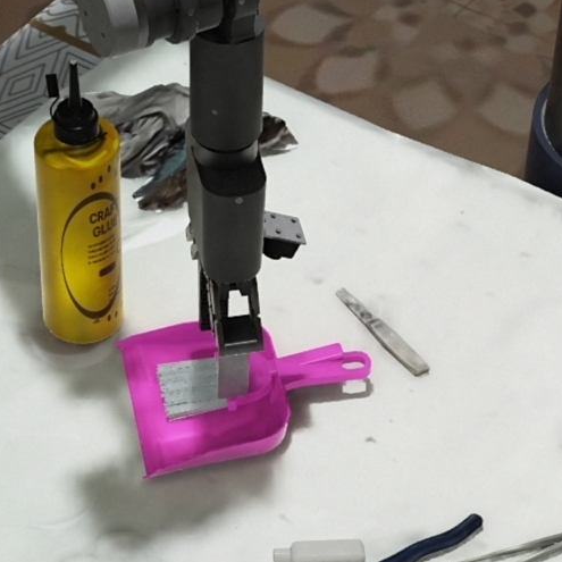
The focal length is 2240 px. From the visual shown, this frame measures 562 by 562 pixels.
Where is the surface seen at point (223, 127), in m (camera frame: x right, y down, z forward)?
(-0.037, -0.098, 1.439)

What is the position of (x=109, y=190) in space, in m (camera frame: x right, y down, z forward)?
(-0.122, -0.064, 1.590)

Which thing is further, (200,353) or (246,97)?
(200,353)

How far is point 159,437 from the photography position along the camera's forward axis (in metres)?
1.62

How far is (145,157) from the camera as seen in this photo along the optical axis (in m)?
1.81

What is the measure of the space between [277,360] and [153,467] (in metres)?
0.12

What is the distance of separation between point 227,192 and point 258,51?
10.0cm

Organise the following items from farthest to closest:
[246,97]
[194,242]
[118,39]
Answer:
[194,242]
[246,97]
[118,39]

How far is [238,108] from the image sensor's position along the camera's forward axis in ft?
4.69

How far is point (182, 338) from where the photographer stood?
1684 millimetres

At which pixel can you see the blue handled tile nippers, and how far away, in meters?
[456, 533], 1.558 meters

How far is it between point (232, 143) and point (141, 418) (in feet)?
0.89

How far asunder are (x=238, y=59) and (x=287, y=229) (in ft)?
0.58

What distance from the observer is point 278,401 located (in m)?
1.64

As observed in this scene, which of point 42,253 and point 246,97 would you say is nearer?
point 246,97

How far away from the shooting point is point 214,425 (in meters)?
1.63

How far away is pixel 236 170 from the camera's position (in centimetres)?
147.0

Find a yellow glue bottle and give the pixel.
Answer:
(78, 192)

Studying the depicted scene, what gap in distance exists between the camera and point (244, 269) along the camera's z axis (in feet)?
4.92
